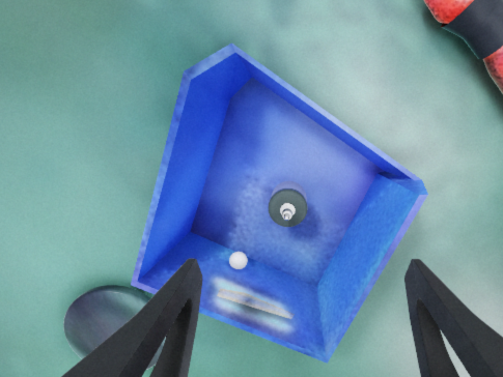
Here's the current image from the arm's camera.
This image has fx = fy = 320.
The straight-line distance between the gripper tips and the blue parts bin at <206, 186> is 3.6 inches.
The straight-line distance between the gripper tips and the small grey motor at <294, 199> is 1.9 inches.
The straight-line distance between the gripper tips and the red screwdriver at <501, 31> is 5.5 inches.
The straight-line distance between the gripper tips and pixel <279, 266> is 3.1 inches.
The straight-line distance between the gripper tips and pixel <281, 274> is 3.1 inches.
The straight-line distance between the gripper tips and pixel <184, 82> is 3.5 inches.
